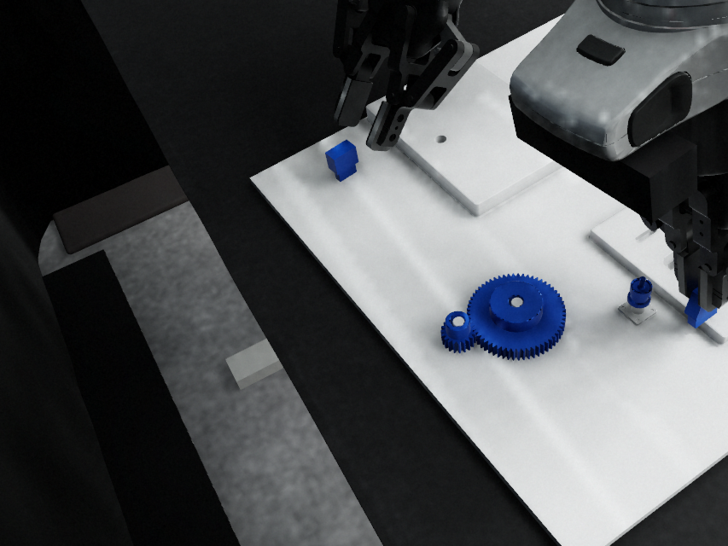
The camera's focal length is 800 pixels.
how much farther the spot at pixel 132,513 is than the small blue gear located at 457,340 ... 918 millimeters
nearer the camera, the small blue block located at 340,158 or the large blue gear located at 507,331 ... the large blue gear
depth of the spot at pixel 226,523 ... 1386 millimeters
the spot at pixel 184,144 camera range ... 695 millimeters
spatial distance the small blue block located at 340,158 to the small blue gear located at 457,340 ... 184 millimeters
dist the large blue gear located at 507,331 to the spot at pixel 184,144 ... 344 millimeters
